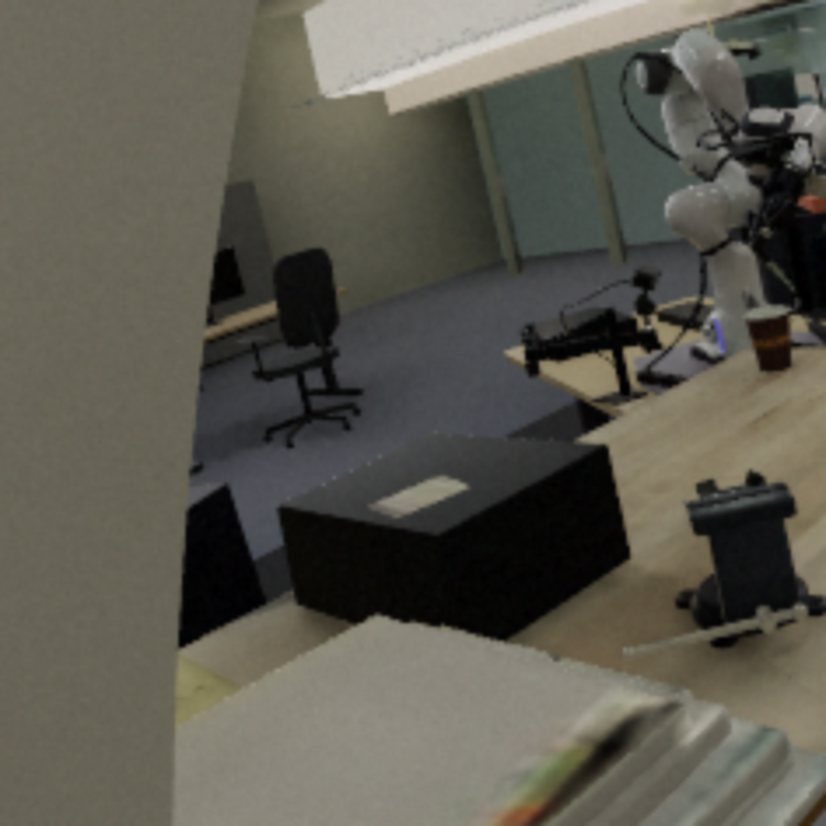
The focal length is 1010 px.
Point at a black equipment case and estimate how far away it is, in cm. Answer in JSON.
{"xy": [498, 512], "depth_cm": 101.5}
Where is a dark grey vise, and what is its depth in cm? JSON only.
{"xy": [761, 586], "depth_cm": 86.0}
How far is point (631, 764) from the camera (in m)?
0.556
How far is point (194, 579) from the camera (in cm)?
219.0
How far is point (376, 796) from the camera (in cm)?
56.1
